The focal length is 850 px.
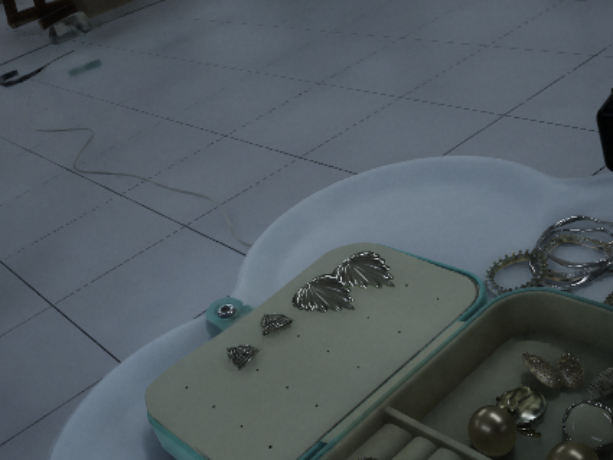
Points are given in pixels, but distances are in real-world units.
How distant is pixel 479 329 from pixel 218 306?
0.526ft

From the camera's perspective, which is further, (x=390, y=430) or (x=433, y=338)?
(x=433, y=338)

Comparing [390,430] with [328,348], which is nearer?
[390,430]

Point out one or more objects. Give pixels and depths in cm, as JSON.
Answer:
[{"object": "perforated butterfly earring", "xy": [566, 368], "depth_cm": 36.3}, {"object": "silver fan earring", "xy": [365, 264], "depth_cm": 44.8}]

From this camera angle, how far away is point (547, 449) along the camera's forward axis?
33.7cm

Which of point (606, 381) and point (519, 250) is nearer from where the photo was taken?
point (606, 381)

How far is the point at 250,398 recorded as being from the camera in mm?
391

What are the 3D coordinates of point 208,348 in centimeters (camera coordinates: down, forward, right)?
(6.0, 43.0, -5.0)

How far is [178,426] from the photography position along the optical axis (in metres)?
0.39

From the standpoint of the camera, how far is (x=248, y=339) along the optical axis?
42.7 centimetres

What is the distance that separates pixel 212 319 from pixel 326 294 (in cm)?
7.3

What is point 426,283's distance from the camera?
42.6 cm

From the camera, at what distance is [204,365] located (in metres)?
0.42

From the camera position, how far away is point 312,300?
0.44 metres

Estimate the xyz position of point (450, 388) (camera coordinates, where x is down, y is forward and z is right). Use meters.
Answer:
(0.070, 0.379, 0.064)

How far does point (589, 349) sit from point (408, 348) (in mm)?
78

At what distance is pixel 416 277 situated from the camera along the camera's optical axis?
432 mm

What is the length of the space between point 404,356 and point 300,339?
5.6cm
